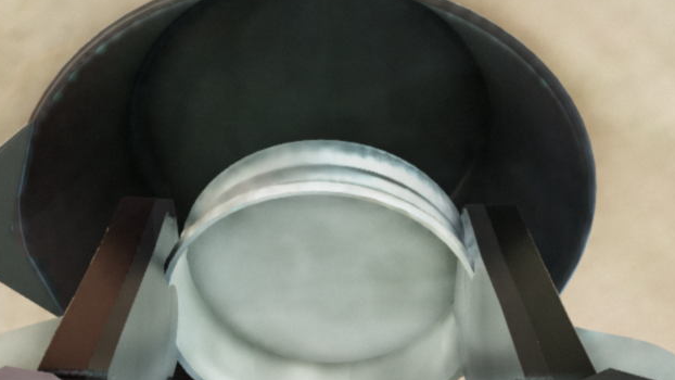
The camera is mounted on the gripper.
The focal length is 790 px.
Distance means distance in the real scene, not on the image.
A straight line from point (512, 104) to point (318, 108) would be 4 centimetres long.
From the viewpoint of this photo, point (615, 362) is 8 centimetres away.
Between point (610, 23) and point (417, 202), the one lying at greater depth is point (610, 23).
